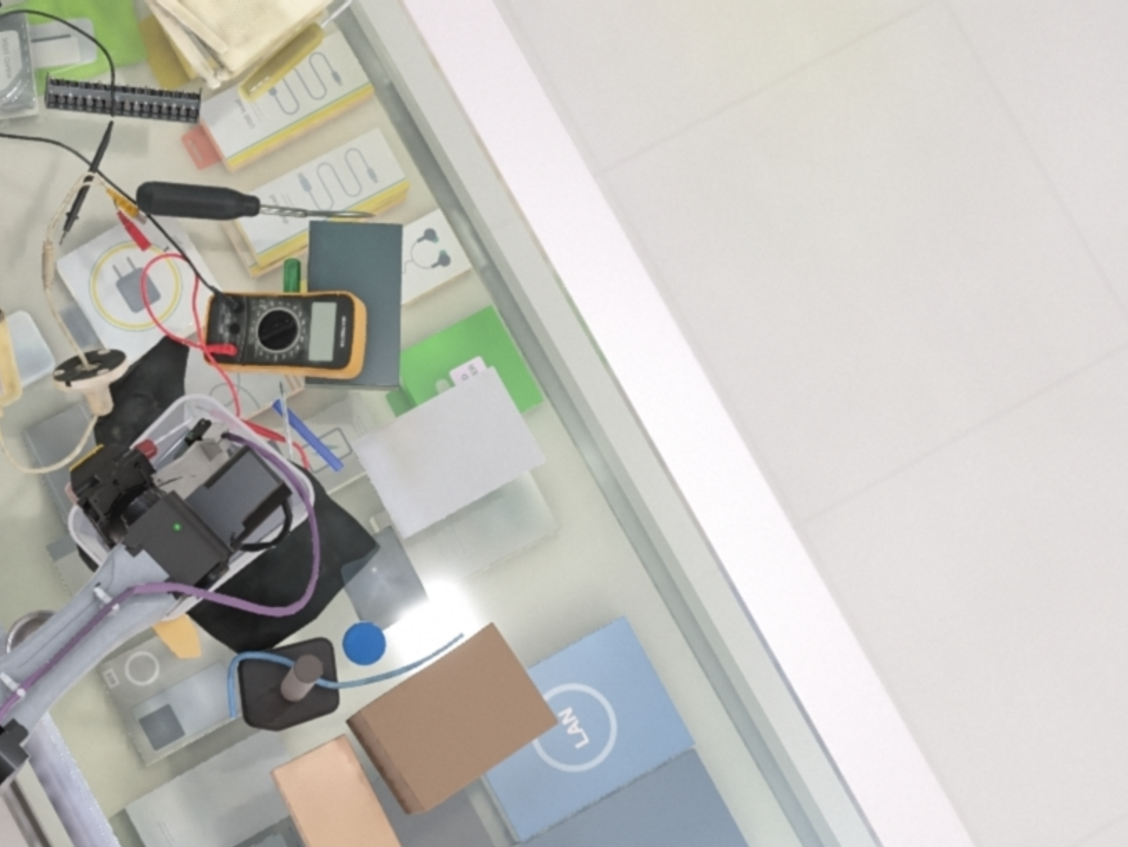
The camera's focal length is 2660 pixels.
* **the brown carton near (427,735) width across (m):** 0.10
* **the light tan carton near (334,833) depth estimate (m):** 2.28
